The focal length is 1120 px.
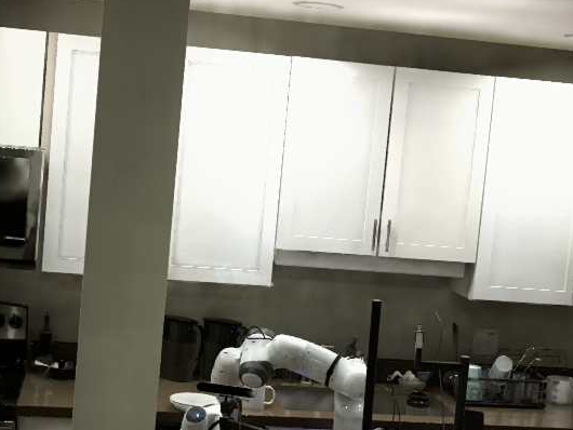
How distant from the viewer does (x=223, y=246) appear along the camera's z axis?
4.434 m

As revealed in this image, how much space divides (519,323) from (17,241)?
7.321ft

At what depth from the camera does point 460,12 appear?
3.807 m

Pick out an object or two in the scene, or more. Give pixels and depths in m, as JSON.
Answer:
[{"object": "black dish rack", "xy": [517, 386], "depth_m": 4.663}]

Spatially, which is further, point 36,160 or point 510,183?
point 510,183

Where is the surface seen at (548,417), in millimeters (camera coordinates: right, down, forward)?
(1069, 827, 4552)

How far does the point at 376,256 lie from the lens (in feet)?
14.939

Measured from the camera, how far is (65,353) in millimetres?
4664

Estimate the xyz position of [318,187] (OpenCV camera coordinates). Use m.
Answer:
(0.127, -0.110, 4.471)

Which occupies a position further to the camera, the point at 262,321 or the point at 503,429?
the point at 262,321

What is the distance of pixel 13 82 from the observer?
425.4 centimetres

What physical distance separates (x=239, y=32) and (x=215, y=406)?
5.281 feet

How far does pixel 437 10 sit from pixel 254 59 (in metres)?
0.858

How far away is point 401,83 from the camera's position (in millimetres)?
4474

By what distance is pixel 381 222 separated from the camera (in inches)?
178.28

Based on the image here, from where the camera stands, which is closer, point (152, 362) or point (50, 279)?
point (152, 362)

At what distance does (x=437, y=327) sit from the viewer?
494.5cm

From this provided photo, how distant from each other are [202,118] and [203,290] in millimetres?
797
